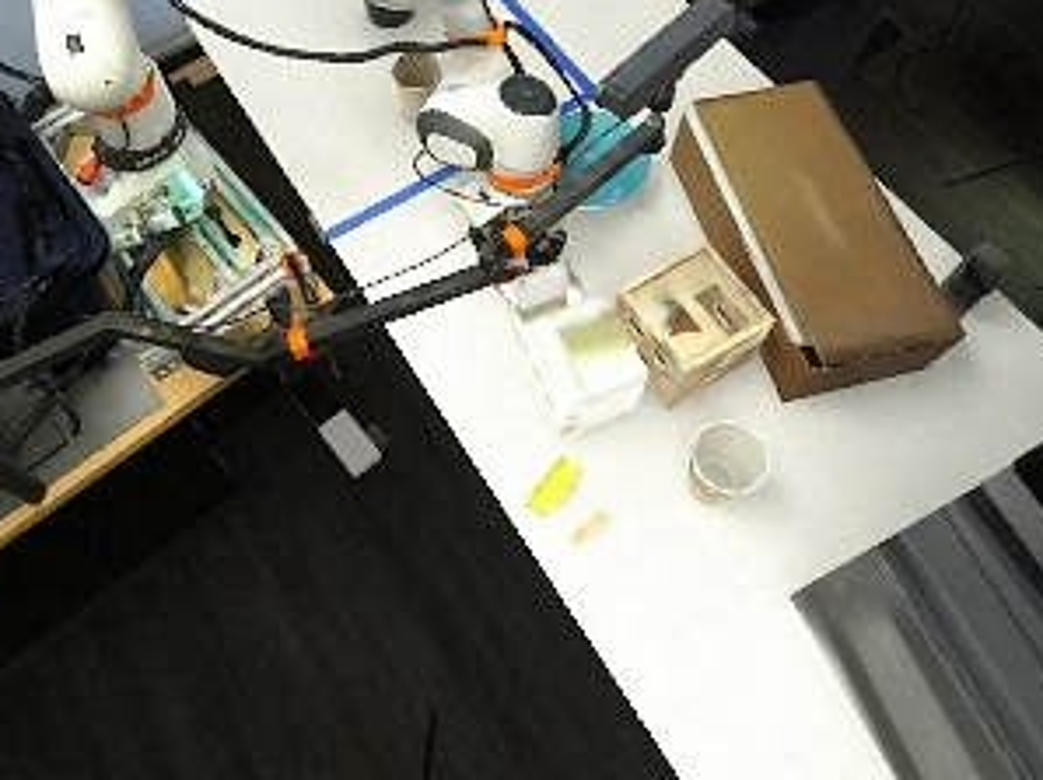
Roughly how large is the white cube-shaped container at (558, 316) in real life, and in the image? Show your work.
Real size ≈ 22.8 cm
Edges: (537, 270), (612, 419)
Apparent size = √((612 − 537)² + (419 − 270)²) = 167 px
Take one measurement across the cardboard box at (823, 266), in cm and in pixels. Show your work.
Real size ≈ 44.1 cm
Edges: (737, 94), (880, 380)
Apparent size = √((880 − 737)² + (380 − 94)²) = 320 px
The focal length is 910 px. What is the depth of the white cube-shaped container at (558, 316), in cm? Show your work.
Distance from the camera = focal length × real size / apparent size = 910 × 22.8 / 167 = 124.2 cm
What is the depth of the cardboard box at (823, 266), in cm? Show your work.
Distance from the camera = focal length × real size / apparent size = 910 × 44.1 / 320 = 125.4 cm
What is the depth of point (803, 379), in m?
1.153
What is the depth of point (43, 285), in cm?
111.1
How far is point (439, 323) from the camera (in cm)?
134.6
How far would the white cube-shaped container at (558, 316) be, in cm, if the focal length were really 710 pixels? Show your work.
Distance from the camera = focal length × real size / apparent size = 710 × 22.8 / 167 = 96.9 cm
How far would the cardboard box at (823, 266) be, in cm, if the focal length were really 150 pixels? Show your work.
Distance from the camera = focal length × real size / apparent size = 150 × 44.1 / 320 = 20.7 cm
